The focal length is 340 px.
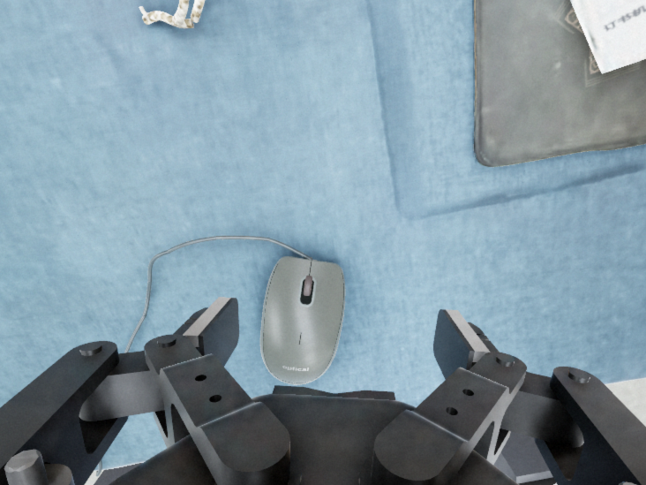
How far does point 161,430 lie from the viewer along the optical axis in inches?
3.77

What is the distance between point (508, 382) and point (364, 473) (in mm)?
51

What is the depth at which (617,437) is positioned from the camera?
67mm

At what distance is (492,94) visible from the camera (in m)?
0.241

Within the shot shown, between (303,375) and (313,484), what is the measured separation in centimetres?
20.9

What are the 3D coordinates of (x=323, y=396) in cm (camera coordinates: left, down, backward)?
(0.0, 3.9, -8.1)

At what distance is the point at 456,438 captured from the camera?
5.7 centimetres

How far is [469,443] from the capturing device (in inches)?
2.39

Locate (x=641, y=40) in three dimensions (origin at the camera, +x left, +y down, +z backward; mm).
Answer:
(-184, -114, -203)

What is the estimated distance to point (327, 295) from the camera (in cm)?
24.7

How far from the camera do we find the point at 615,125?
0.804 feet

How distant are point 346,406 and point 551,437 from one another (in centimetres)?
6.3

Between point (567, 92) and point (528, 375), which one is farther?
point (567, 92)

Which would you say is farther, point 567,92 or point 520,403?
point 567,92

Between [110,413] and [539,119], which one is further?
[539,119]

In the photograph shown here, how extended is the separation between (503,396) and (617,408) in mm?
30

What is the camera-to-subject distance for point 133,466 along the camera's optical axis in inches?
17.38
